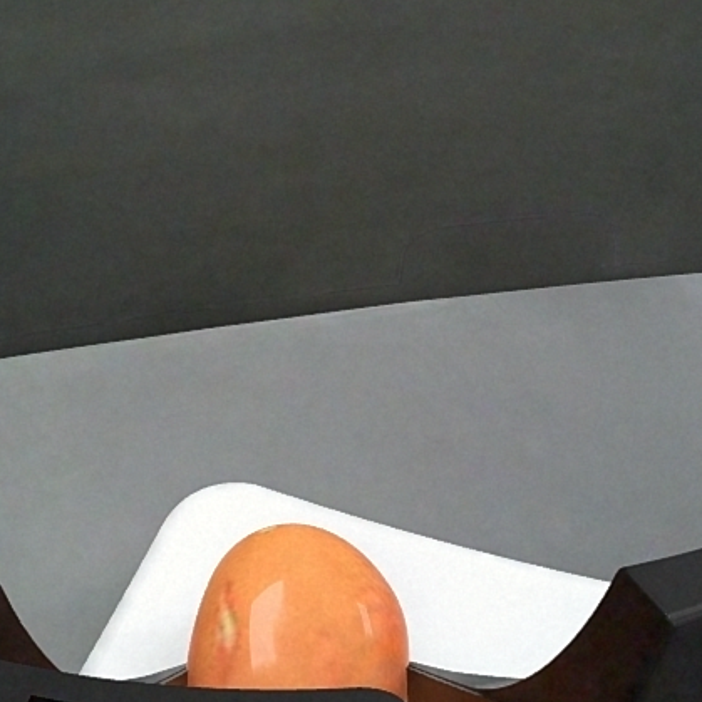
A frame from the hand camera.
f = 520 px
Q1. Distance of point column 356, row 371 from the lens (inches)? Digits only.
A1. 16.1

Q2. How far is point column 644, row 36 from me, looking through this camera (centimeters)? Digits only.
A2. 51.4

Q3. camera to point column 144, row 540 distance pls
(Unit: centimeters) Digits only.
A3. 28.8

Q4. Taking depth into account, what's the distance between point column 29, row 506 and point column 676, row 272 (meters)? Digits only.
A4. 1.063

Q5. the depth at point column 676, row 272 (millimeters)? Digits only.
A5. 876

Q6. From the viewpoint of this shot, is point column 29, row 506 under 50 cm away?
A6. Yes.

